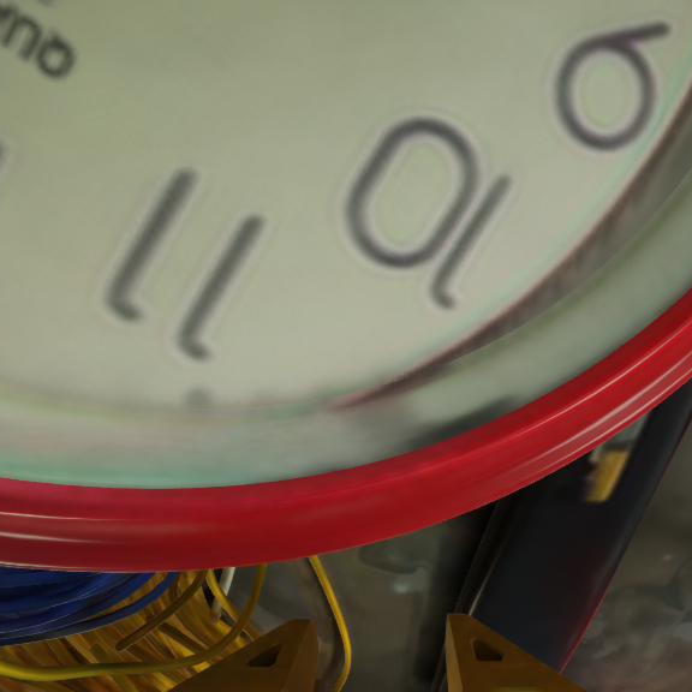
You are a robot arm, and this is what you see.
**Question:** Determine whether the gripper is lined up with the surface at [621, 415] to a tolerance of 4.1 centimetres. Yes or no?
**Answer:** No

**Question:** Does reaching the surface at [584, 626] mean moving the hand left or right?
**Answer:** Right

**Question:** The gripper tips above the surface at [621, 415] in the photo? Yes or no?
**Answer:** No

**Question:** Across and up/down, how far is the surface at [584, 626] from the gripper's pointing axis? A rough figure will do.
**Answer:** Right: 7 centimetres, down: 5 centimetres

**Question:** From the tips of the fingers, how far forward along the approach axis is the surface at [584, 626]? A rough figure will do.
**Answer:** 4 centimetres

